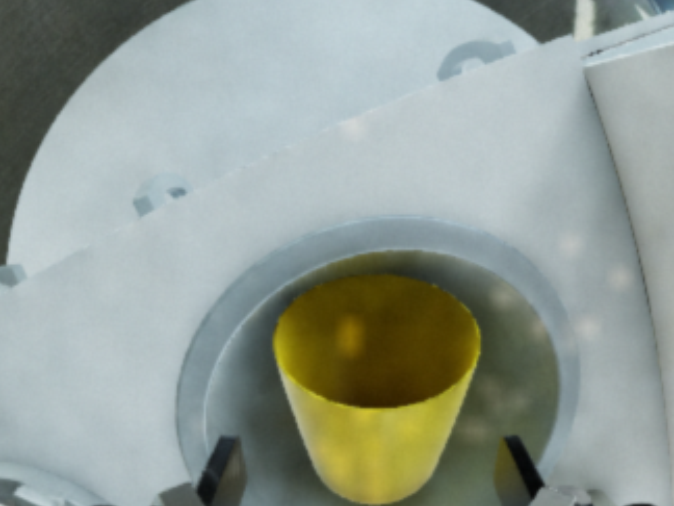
Operator: In the tool frame, what's the up-or-down component of the offset to the spot at (x=656, y=363) from the tool axis (centimeters)?
Robot: Up by 0.5 cm.
Operator: If I wanted my jaws lined up with the spot at (x=656, y=363), how far would I slide sideways (centimeters)?
Robot: Right by 13.7 cm.
Operator: I need the offset from my fingertips to the spot at (x=575, y=94) along my own left/right, up/down and forward/back axes. Measure in centimeters.
Robot: Right by 7.9 cm; up by 12.3 cm; forward by 3.1 cm.
Operator: left/right + up/down from the tool axis to the spot at (x=192, y=209)
Measure in centimeters.
Robot: Left by 5.9 cm; up by 8.2 cm.
Operator: how far to the yellow cup at pixel (x=369, y=392) from the fingertips
Measure in centimeters.
Robot: ~7.2 cm.
